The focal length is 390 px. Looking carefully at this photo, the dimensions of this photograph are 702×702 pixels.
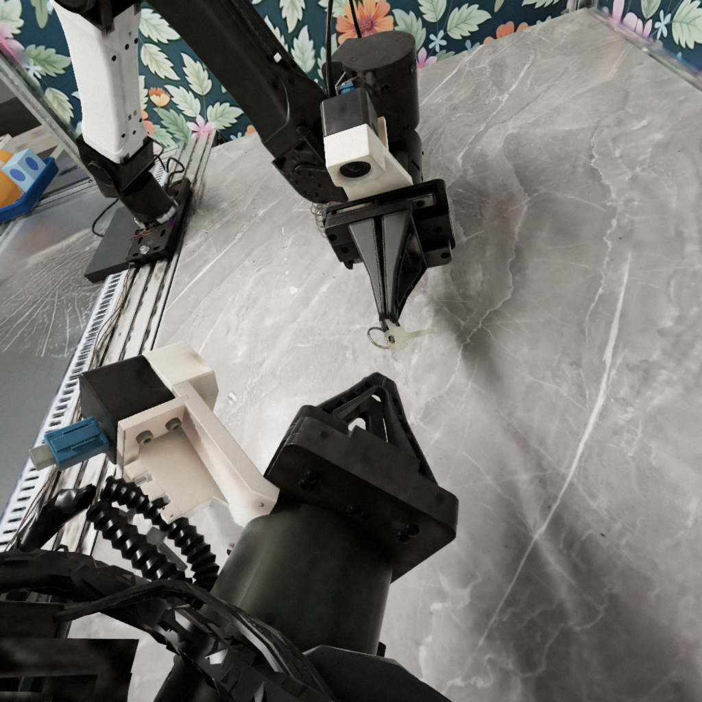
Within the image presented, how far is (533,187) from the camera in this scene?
0.452 m

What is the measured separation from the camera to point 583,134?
1.570 ft

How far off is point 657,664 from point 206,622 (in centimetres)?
25.4

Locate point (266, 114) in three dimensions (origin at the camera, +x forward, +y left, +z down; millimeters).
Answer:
(361, 77, -216)

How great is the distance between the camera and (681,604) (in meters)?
0.224

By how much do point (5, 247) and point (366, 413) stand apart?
1010 millimetres

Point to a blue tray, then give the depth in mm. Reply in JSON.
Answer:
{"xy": [48, 176], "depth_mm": 957}

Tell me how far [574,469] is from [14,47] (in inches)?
42.92

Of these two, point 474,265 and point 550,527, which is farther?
point 474,265

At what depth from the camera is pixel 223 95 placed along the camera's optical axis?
80.6 centimetres

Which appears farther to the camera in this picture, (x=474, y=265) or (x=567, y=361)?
(x=474, y=265)

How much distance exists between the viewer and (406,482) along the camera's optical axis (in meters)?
0.133

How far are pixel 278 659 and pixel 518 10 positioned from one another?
3.257 ft

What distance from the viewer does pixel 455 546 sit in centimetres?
27.4

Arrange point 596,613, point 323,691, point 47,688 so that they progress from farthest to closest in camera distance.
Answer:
point 596,613 > point 47,688 > point 323,691

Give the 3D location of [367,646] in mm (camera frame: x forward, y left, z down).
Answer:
(122, -5, 91)

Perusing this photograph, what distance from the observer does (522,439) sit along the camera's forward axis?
301 mm

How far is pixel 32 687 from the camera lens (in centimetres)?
30.3
